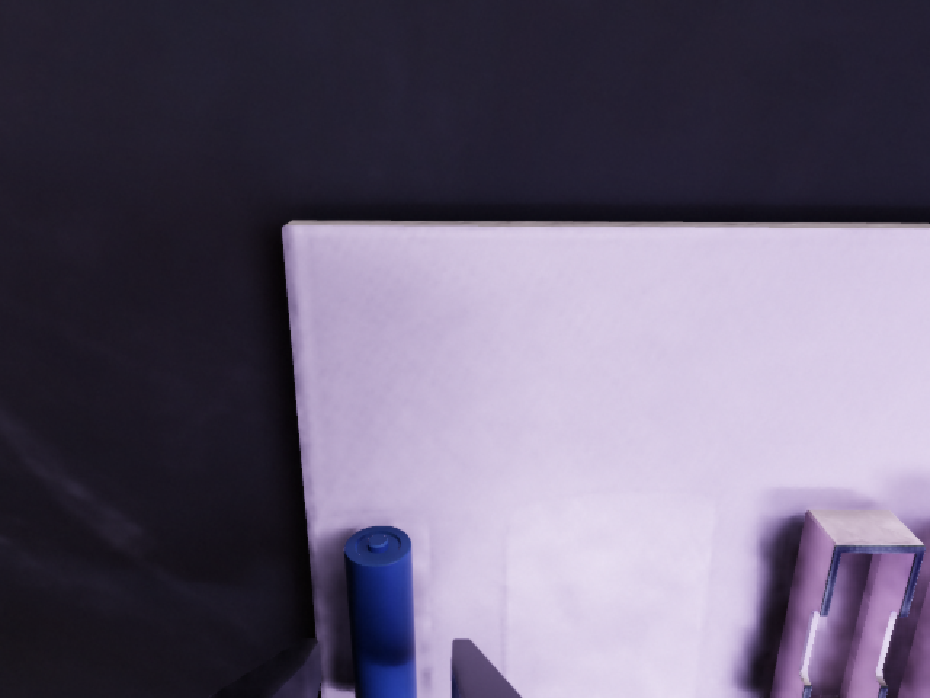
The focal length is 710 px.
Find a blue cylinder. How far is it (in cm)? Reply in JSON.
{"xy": [388, 548], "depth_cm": 15.1}
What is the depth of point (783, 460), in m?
0.153
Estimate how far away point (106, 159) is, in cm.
13.8
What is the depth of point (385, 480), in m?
0.155
